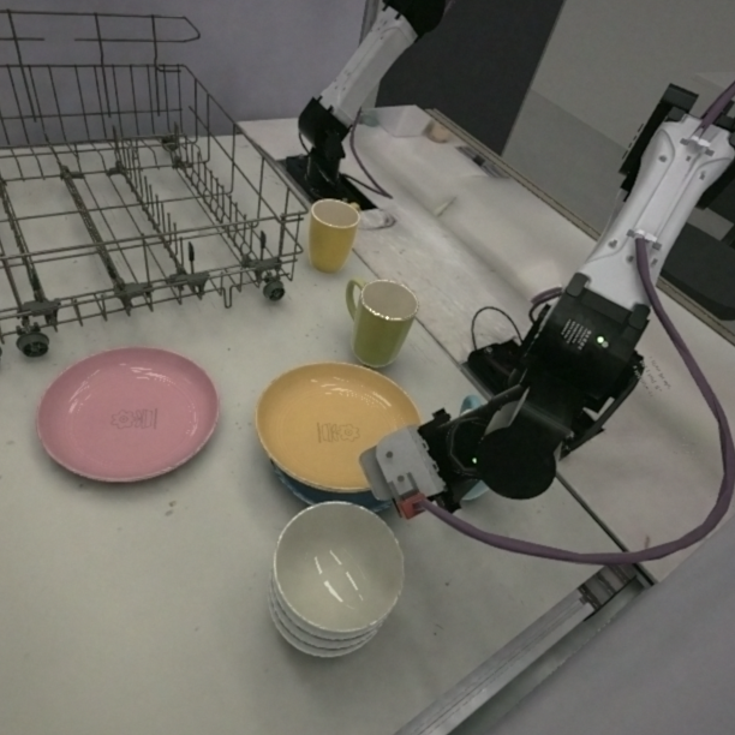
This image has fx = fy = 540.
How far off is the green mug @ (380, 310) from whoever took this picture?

Approximately 31.8 in

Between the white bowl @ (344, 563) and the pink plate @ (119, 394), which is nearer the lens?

The white bowl

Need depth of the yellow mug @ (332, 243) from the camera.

Approximately 34.3 in

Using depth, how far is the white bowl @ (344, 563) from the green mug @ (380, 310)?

Approximately 15.7 in

